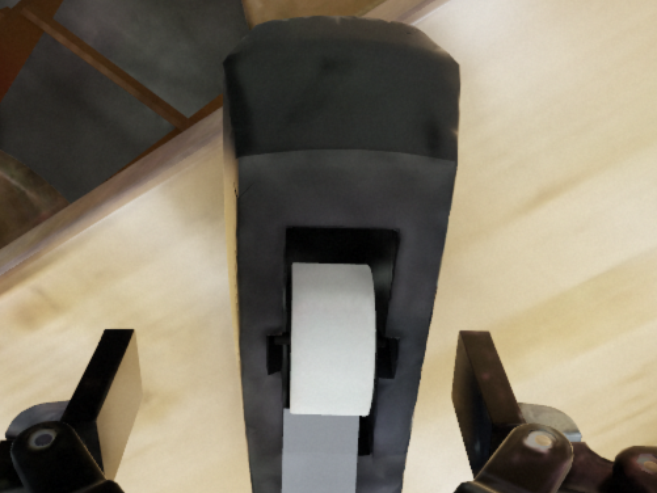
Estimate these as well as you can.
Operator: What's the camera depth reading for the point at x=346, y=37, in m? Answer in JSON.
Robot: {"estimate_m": 0.164}
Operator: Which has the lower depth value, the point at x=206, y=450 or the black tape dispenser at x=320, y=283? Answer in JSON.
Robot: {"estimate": "black tape dispenser at x=320, y=283"}
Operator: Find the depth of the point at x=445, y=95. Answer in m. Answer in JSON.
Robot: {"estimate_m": 0.154}
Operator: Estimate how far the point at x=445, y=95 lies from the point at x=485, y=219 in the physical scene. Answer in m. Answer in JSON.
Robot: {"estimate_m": 0.067}
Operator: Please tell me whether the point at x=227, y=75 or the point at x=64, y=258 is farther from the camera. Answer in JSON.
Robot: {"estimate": "point at x=64, y=258"}
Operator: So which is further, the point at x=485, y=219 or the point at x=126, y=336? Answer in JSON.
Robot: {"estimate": "point at x=485, y=219"}
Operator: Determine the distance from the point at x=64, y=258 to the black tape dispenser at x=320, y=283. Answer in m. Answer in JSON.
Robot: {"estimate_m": 0.092}
